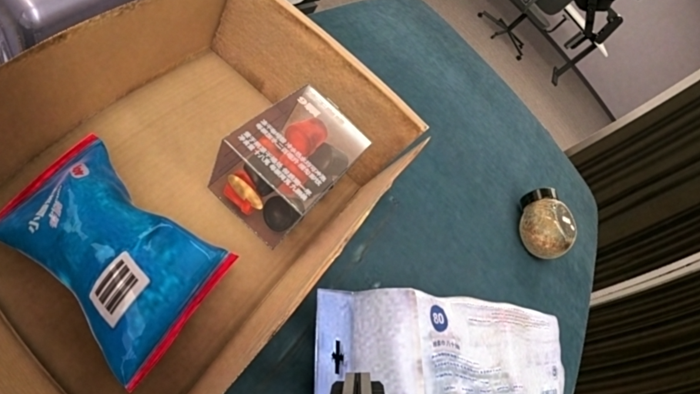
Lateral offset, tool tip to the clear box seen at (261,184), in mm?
Left 72 mm.
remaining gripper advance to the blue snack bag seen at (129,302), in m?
About 0.011 m.
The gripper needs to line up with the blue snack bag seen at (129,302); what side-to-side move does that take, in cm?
Left 14.3 cm.
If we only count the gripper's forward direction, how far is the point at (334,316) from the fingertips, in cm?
About 7.0 cm.
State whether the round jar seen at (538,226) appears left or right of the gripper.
Right.
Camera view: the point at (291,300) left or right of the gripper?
Left.
